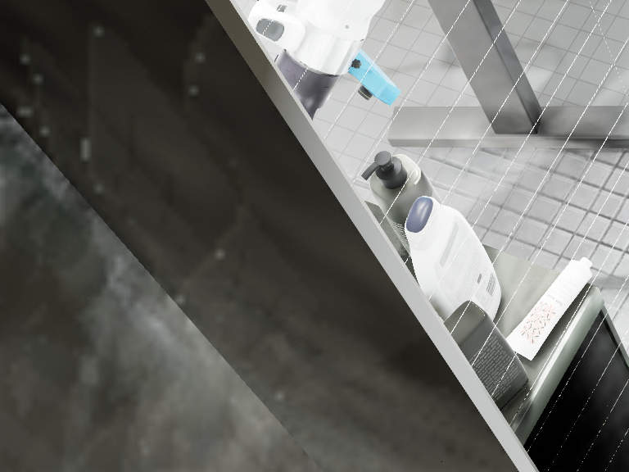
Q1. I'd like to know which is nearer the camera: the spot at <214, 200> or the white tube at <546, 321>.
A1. spot at <214, 200>

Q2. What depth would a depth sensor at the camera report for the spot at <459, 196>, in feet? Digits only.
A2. 11.4

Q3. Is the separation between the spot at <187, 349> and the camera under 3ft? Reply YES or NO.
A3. NO.

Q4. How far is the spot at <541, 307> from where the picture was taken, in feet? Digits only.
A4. 7.1

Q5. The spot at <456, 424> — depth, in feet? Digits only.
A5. 6.8

